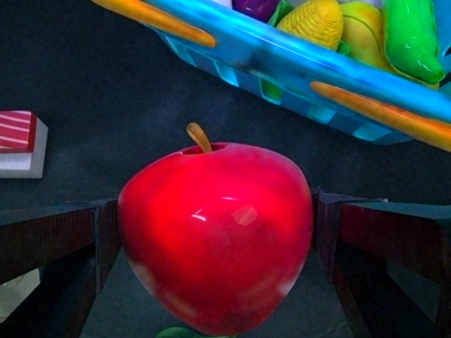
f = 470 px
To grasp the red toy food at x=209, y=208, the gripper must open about 4.9 cm.
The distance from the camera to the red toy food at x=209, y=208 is 10.9 cm.
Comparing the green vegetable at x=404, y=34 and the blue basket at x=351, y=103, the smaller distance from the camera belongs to the blue basket.
